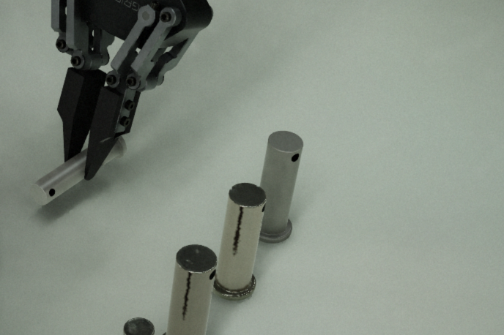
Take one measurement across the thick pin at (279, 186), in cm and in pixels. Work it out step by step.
Physical span ≈ 1.9 cm
Opposite edges: (260, 184), (294, 189)
Span in the image = √((294 − 260)² + (189 − 184)²) = 34 px
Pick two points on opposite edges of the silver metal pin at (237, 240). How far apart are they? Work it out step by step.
Physical span ≈ 1.9 cm
Opposite edges: (221, 238), (257, 244)
Span in the image = √((257 − 221)² + (244 − 238)²) = 36 px
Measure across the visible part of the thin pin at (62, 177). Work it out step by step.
Physical span ≈ 1.4 cm
Opposite edges: (56, 167), (69, 187)
Span in the image = √((69 − 56)² + (187 − 167)²) = 24 px
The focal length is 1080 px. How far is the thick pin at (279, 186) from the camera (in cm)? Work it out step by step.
Distance from the camera = focal length × physical span ÷ span in the image = 1080 × 1.9 ÷ 34 = 60.4 cm
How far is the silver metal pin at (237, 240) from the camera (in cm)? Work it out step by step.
Distance from the camera = focal length × physical span ÷ span in the image = 1080 × 1.9 ÷ 36 = 57.0 cm
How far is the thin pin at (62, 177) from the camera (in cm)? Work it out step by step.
Distance from the camera = focal length × physical span ÷ span in the image = 1080 × 1.4 ÷ 24 = 63.0 cm
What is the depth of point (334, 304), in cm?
59.0
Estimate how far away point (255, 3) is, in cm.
84.2
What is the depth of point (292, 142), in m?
0.594
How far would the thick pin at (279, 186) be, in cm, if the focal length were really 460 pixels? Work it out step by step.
Distance from the camera = focal length × physical span ÷ span in the image = 460 × 1.9 ÷ 34 = 25.7 cm
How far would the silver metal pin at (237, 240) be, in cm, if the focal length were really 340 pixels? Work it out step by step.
Distance from the camera = focal length × physical span ÷ span in the image = 340 × 1.9 ÷ 36 = 17.9 cm
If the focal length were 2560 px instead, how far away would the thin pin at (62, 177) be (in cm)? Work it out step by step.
Distance from the camera = focal length × physical span ÷ span in the image = 2560 × 1.4 ÷ 24 = 149.3 cm
